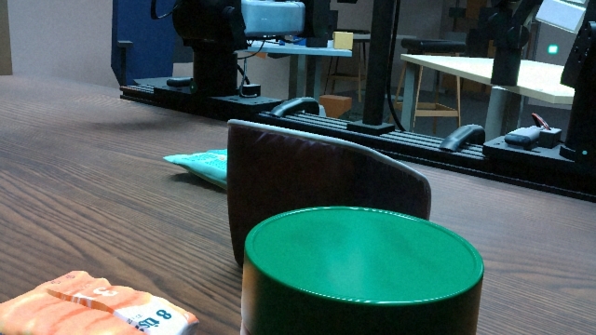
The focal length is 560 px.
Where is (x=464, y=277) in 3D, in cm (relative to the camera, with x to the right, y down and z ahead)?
(4.2, 2.8, 14.2)

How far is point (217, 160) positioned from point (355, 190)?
0.242 meters

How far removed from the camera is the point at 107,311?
22.8 cm

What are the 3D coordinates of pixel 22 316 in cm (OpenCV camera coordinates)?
(-10.9, 5.9, 22.2)

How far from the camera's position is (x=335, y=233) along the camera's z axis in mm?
167

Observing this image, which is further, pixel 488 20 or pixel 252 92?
pixel 488 20

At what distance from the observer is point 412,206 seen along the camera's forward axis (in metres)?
0.320

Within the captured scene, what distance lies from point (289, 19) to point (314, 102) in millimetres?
215

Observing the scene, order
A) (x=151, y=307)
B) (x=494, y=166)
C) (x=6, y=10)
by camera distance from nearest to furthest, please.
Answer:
(x=151, y=307)
(x=494, y=166)
(x=6, y=10)

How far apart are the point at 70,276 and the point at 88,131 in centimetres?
44.0

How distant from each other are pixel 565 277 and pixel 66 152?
0.467 metres

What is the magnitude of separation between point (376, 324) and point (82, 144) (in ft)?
1.770

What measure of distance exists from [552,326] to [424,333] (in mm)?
193

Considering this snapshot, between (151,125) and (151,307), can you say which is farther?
(151,125)

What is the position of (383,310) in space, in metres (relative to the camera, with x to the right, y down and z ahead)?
(0.019, 0.032, 0.126)

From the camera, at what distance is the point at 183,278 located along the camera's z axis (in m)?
0.317

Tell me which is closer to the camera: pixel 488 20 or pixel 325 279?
pixel 325 279

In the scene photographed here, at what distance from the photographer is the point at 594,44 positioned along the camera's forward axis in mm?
456

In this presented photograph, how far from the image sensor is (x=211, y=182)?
0.476 m

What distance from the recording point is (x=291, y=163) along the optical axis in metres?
0.276

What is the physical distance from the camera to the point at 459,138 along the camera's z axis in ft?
1.907

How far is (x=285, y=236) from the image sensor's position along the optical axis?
162 millimetres

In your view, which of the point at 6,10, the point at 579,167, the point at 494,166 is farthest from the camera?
the point at 6,10
